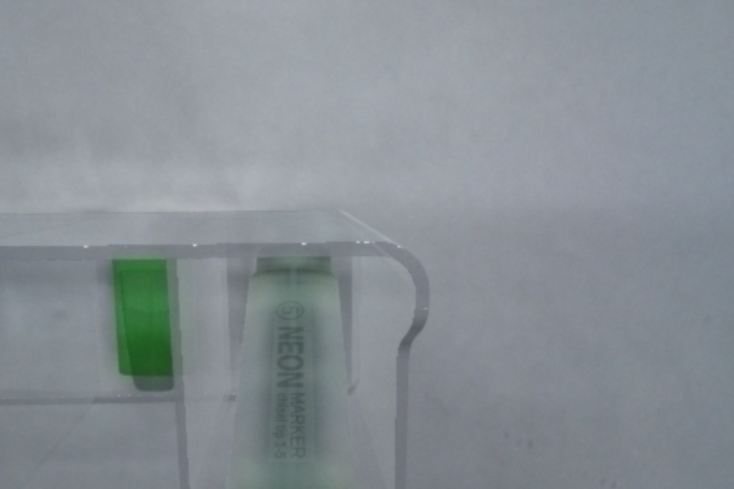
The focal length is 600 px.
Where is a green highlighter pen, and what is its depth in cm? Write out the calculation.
Position in the image: (286, 371)
Edge pixels: (233, 430), (350, 430)
Size in the image = 350 - 233 = 117 px
Physical size ≈ 2.4 cm
Distance = focal length · physical size / size in the image = 600 · 2.4 / 117 = 12.3 cm
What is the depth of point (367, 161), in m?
0.187
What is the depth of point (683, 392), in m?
0.205
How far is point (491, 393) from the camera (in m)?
0.204
